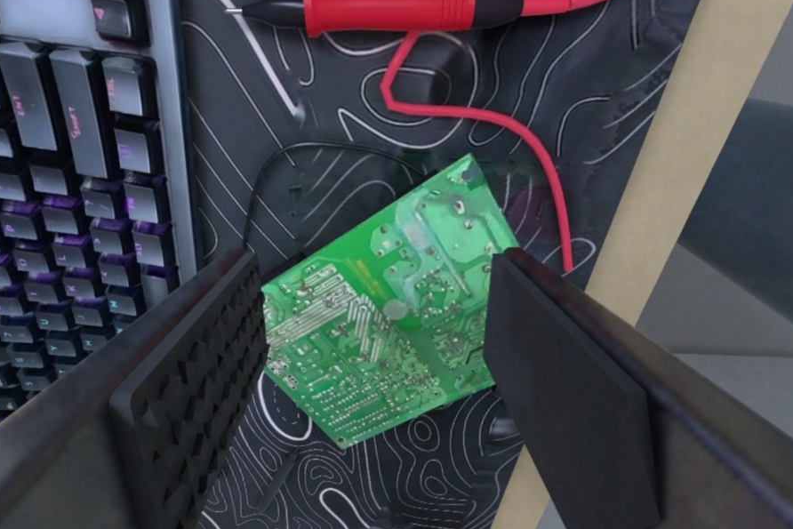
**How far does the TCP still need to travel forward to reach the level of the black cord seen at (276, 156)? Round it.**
Around 13 centimeters.

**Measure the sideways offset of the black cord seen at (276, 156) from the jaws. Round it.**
5 centimeters left.

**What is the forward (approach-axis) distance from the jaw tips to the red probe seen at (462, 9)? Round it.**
Around 11 centimeters.

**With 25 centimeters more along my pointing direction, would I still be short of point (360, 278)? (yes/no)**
No.

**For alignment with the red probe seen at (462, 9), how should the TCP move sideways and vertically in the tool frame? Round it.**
4 centimeters right, 8 centimeters up.

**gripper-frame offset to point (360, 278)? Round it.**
1 centimeter left, 3 centimeters down, 10 centimeters forward.

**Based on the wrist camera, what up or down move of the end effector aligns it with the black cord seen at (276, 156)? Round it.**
2 centimeters up.

